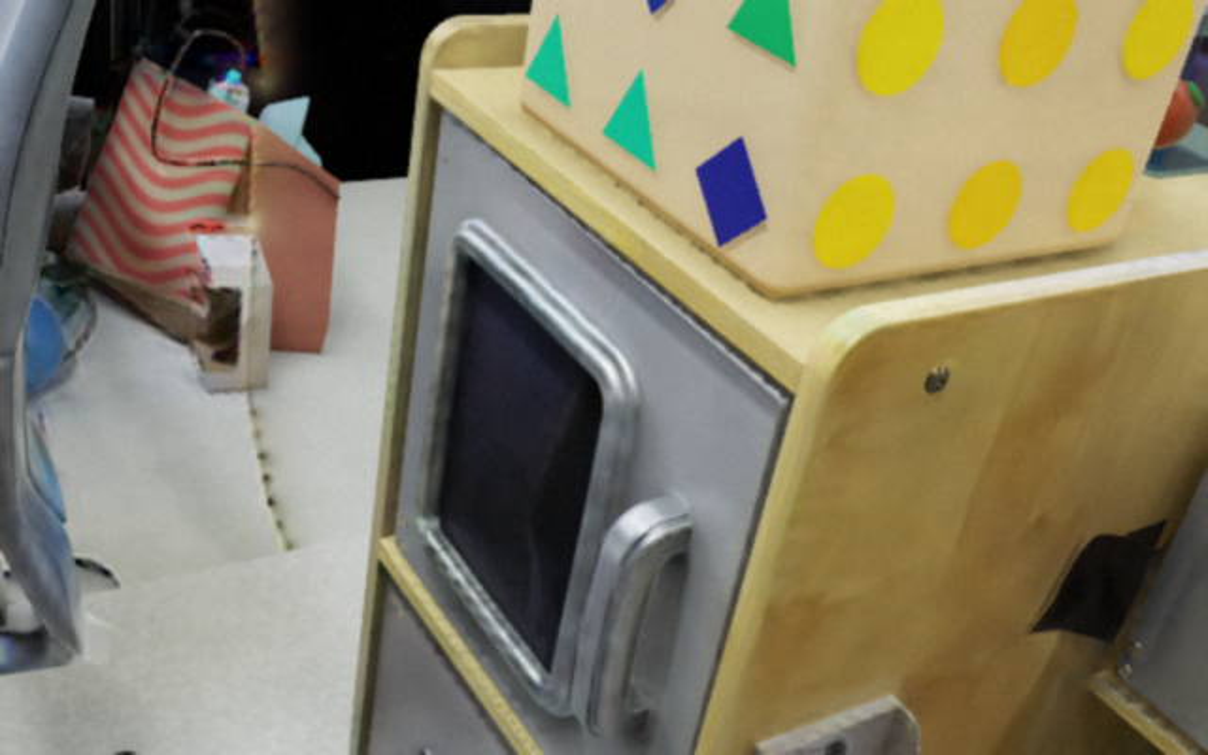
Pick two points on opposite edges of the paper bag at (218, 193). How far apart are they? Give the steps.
Physical span ≈ 40.4 cm
Opposite edges: (102, 150), (335, 236)
Apparent span = sqrt((335 - 102)^2 + (236 - 150)^2) = 248 px
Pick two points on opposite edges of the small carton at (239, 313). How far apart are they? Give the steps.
Physical span ≈ 12.3 cm
Opposite edges: (190, 312), (271, 314)
Apparent span = sqrt((271 - 190)^2 + (314 - 312)^2) = 81 px
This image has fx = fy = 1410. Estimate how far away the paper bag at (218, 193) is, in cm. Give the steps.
Distance = focal length * physical span / apparent span = 1410 * 40.4 / 248 = 229.7 cm
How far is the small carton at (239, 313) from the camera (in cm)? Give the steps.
Distance = focal length * physical span / apparent span = 1410 * 12.3 / 81 = 214.1 cm
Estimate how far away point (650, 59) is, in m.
0.497
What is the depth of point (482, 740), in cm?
68.4
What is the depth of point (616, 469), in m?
0.528
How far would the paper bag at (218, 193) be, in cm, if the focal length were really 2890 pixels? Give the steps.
Distance = focal length * physical span / apparent span = 2890 * 40.4 / 248 = 470.8 cm
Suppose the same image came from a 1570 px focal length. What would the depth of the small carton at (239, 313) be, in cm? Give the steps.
Distance = focal length * physical span / apparent span = 1570 * 12.3 / 81 = 238.4 cm
